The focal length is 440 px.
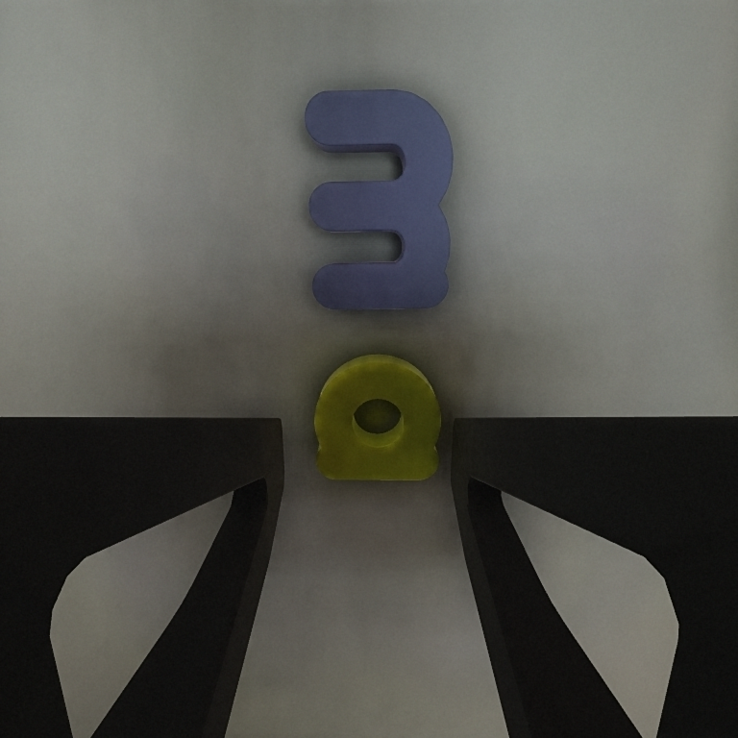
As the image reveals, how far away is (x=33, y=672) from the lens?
0.026m

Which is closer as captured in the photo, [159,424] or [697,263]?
[159,424]

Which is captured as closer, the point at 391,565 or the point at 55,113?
the point at 55,113

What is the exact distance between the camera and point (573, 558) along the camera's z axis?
0.341ft

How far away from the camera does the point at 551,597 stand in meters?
0.107

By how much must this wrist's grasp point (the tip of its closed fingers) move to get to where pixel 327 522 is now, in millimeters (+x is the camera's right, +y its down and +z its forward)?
(-9, 19, 13)

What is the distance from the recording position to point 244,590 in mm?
64

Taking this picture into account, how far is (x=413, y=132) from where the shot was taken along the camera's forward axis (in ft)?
0.239

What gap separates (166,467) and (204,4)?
0.260 ft

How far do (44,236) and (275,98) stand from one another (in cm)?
5.2

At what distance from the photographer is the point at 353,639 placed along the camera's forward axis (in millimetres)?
111

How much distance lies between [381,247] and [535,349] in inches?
1.49

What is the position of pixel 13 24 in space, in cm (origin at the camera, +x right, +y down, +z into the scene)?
(-6.1, -5.9, 7.6)

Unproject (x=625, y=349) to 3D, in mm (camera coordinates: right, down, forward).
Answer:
(53, -4, 90)

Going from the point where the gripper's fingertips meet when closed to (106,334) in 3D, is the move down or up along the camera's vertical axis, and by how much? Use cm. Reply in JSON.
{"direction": "up", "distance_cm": 2.3}

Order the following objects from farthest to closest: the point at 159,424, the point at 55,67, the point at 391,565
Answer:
the point at 391,565 → the point at 55,67 → the point at 159,424

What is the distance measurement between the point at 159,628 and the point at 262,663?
27 mm

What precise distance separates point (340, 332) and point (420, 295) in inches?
0.75

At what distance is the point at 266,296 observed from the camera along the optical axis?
0.088 m

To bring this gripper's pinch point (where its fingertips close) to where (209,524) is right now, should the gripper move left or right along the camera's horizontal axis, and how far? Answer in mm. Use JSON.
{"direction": "left", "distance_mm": 37}

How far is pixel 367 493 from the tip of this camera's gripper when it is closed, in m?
0.016

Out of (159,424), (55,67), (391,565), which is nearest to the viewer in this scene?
(159,424)

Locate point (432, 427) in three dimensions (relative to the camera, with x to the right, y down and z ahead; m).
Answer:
(0.013, 0.012, 0.087)

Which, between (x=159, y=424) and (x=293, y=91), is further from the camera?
(x=293, y=91)

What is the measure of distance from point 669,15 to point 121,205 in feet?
0.337

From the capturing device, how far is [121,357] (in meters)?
0.091

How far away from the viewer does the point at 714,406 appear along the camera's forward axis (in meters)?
0.094
